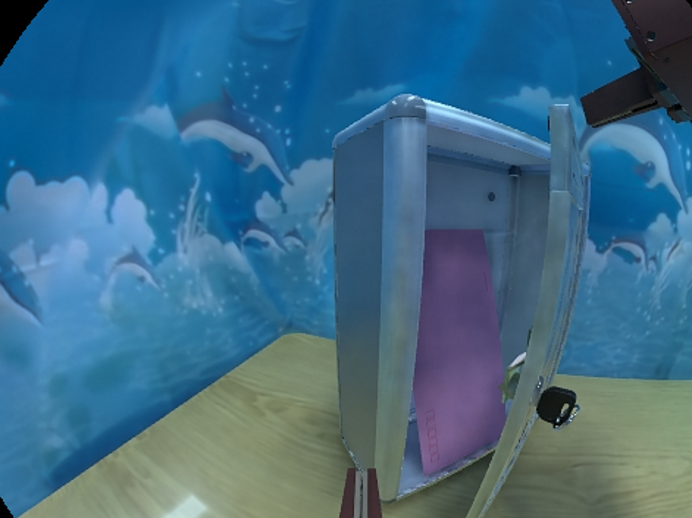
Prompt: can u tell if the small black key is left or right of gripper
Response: Right

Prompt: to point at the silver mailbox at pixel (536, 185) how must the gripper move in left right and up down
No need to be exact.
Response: Right by 18 centimetres; up by 17 centimetres

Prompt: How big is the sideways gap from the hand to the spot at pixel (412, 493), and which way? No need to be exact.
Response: Right by 4 centimetres

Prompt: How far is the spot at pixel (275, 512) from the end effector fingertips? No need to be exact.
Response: 14 centimetres

